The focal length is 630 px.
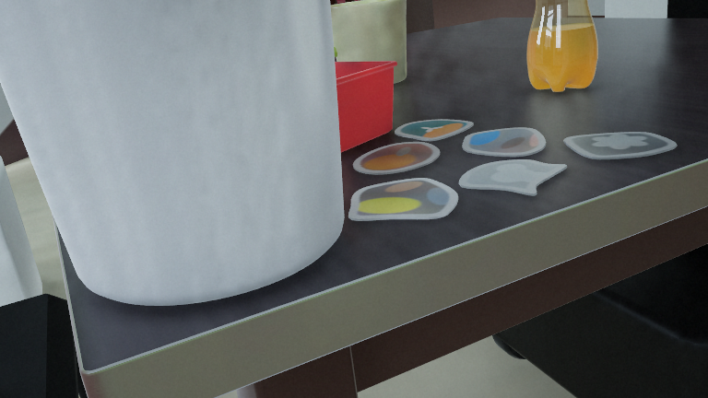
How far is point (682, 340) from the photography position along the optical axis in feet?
2.73

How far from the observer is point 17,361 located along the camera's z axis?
71.7 cm

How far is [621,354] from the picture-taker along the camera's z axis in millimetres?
938

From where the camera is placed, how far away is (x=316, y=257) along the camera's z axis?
0.975ft

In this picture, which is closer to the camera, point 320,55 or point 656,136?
point 320,55

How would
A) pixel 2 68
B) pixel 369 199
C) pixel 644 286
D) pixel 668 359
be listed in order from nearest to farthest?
pixel 2 68
pixel 369 199
pixel 668 359
pixel 644 286

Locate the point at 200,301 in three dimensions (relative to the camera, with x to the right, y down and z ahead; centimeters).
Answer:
(-6.7, 4.5, 27.5)

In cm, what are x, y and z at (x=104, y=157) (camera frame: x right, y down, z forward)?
(-9.7, -1.6, 24.5)

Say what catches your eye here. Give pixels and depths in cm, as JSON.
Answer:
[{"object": "plastic bottle", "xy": [569, 36], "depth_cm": 57.0}, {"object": "picture card", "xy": [650, 144], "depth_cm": 40.9}]

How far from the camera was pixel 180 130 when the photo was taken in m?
0.24

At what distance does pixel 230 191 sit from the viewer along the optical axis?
0.841 ft

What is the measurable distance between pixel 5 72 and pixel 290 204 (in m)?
0.12

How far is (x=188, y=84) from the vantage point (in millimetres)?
236

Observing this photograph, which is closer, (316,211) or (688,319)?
(316,211)

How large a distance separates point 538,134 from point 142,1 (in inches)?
12.50

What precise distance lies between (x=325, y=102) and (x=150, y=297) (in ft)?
0.38

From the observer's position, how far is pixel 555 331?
3.543 ft

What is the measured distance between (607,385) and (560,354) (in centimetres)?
10.6
